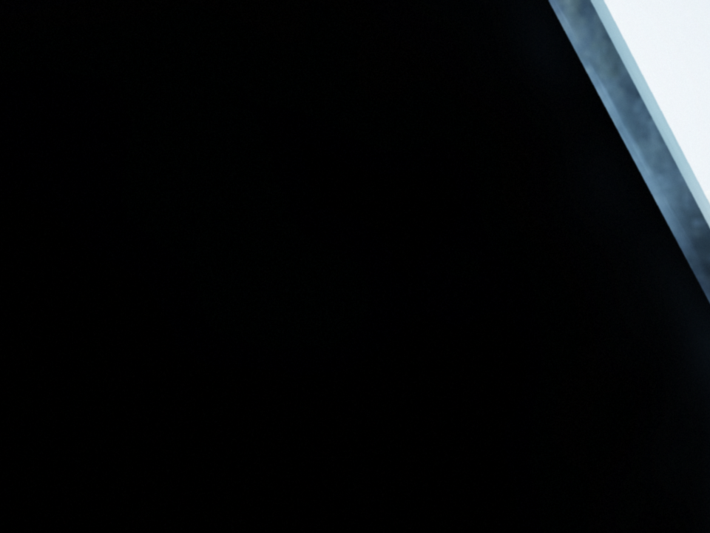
### Which is closest to the camera between the spot at <509, 294> and the spot at <29, 472>?
the spot at <29, 472>

### Can you tell if the spot at <370, 204> is more than 0.2 meters away from the camera?
yes

### How far does the spot at <236, 223> lie from the point of view of this shot? Round it.
0.26 meters

